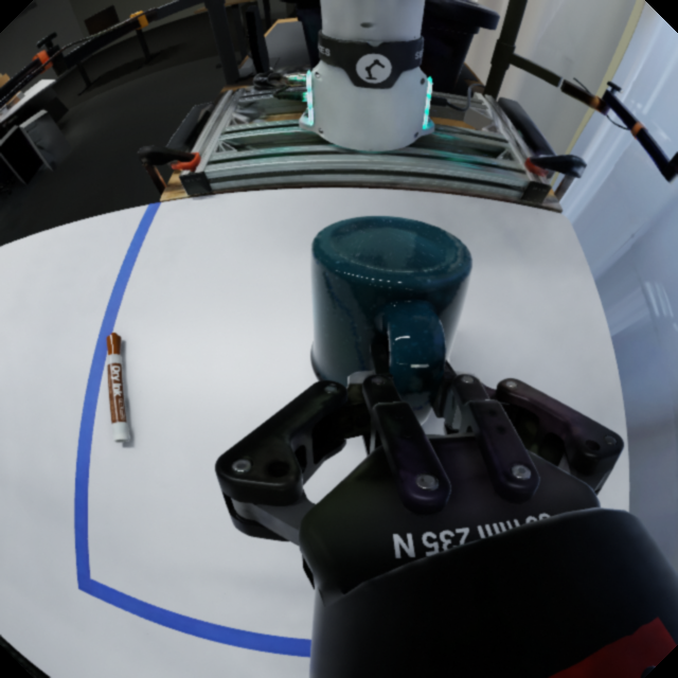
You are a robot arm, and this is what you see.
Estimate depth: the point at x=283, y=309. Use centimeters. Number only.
30.8

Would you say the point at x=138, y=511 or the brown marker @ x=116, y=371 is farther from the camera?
brown marker @ x=116, y=371

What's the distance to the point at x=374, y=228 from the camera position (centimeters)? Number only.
19.4

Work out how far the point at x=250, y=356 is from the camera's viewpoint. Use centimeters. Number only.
29.0

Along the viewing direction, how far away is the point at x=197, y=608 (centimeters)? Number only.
19.8

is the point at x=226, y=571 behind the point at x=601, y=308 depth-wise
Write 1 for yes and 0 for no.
0

